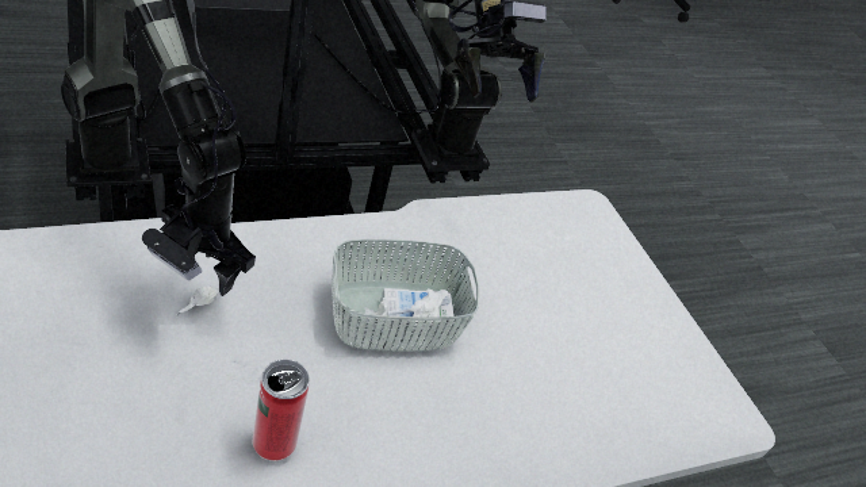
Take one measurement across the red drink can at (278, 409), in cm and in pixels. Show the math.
Real span ≈ 5.4 cm
Opposite edges: (257, 407), (302, 413)
Span in pixels = √((302 − 257)² + (413 − 407)²) = 45 px
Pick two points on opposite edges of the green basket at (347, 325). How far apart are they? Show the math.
Real span ≈ 22.1 cm
Opposite edges: (332, 295), (478, 295)
Span in pixels = 478 − 332 = 146 px
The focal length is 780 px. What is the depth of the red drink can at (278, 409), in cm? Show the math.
Depth = focal length × real span / span in pixels = 780 × 5.4 / 45 = 93.6 cm
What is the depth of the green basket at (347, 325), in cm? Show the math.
Depth = focal length × real span / span in pixels = 780 × 22.1 / 146 = 118.1 cm
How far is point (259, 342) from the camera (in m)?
1.108
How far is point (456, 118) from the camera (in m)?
1.398
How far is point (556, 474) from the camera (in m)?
1.066
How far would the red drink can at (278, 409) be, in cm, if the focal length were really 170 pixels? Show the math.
Depth = focal length × real span / span in pixels = 170 × 5.4 / 45 = 20.4 cm
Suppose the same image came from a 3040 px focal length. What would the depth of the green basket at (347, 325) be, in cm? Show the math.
Depth = focal length × real span / span in pixels = 3040 × 22.1 / 146 = 460.2 cm
